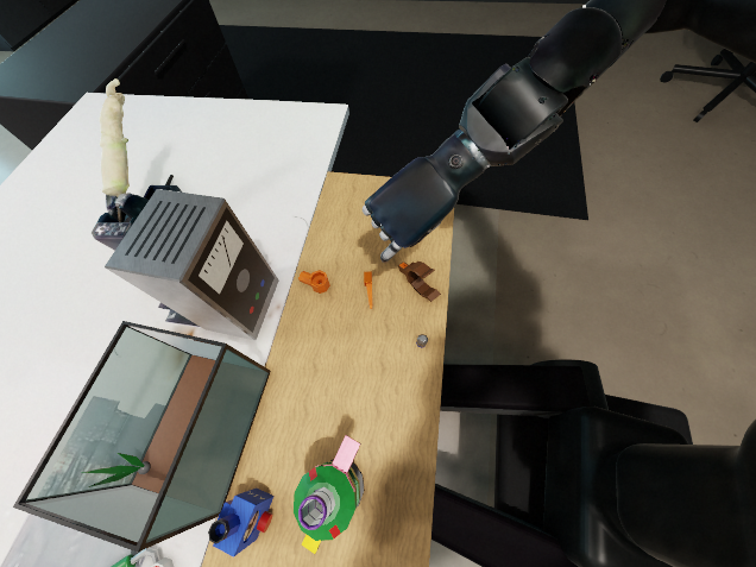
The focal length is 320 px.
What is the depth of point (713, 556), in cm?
28.0
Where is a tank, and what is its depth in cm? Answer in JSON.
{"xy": [147, 442], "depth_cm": 46.0}
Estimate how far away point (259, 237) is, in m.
0.634
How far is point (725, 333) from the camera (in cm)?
120.1
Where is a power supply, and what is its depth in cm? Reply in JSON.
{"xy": [202, 233], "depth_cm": 36.3}
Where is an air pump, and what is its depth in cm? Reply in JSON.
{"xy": [231, 525], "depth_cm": 34.0}
